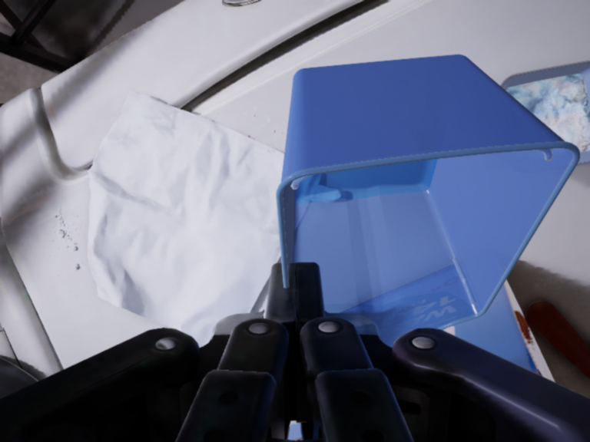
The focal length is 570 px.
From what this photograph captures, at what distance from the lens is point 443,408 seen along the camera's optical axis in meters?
0.111

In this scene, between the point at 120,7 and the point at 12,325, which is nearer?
the point at 12,325

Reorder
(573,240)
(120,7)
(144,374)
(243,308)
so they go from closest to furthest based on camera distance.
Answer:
1. (144,374)
2. (573,240)
3. (243,308)
4. (120,7)

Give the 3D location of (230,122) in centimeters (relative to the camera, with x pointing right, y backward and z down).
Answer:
(-5.8, -50.6, -8.7)

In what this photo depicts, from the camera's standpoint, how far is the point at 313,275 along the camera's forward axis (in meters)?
0.148

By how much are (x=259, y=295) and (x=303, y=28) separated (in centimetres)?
24.0

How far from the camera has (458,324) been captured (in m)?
0.324

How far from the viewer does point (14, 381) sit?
555 mm

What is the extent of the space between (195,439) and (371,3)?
1.585ft

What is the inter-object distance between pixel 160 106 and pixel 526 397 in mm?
482

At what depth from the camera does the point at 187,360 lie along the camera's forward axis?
0.109 m

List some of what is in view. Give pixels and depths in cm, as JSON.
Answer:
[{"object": "black furniture", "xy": [54, 62], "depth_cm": 138.2}]

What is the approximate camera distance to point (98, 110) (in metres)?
0.577

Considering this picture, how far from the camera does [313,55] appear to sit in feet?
1.653

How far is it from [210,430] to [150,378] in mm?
28

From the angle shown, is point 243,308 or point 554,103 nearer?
point 554,103

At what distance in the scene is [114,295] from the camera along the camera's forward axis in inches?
20.69

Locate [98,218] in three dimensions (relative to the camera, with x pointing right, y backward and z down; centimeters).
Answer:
(-18.2, -52.9, -0.2)
